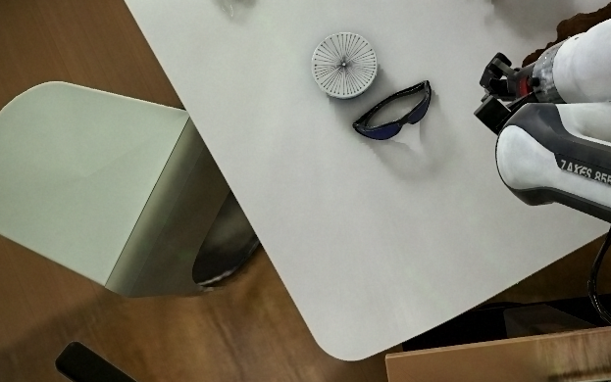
Looking at this photo, what's the depth of the round container at [353, 63]? [mm] Leave out the unit.
=> 1055
Please report the distance between the lens and the dark sunglasses at [387, 129]. [mm] Leave out the unit.
=> 1043
What distance is point [295, 358] from the camera at? [mm] Leave out the unit.
=> 1796
Find the real distance, not the image one, between the dark sunglasses at [387, 129] and the round container at [353, 63]. [mm] Leave out the unit.
=> 118
How far does the camera sit from point [41, 276]? [mm] Leave out the unit.
=> 1912
how far point [328, 183] from point [233, 370]
[mm] Leave out the unit.
=> 917
Depth to point [328, 183], please. [mm] Leave out the unit.
=> 1080
